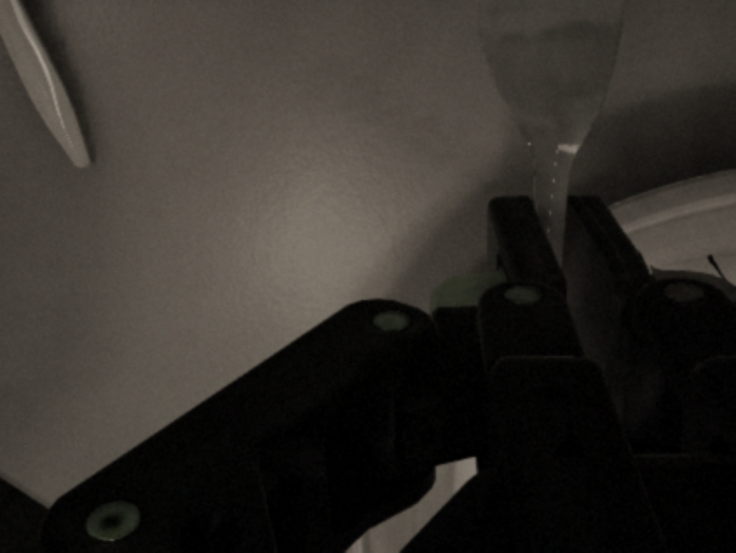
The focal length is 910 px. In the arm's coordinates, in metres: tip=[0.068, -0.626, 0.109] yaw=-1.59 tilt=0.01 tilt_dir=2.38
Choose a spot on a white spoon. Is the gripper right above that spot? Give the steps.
White spoon: pixel (39, 81)
Where the gripper would land: (491, 114)
Gap right in the image ≈ -0.116 m
Gap up in the image ≈ 0.017 m
Image right, in the arm's axes = (cos(yaw), sin(yaw)) = (cos(-1.59), sin(-1.59)) = (-0.019, -1.000)
Image up, in the arm's axes = (-sin(yaw), cos(yaw)) = (1.000, -0.019)
Move = gap right × image right + gap up × image up = -0.116 × (-0.019, -1.000) + 0.017 × (1.000, -0.019) = (0.019, 0.116) m
Target = tip + move = (0.068, -0.626) + (0.019, 0.116) = (0.087, -0.510) m
Length of the move = √(0.019² + 0.116²) = 0.118 m
Lined up (within 0.02 m)? 0.118 ≥ 0.02, so no
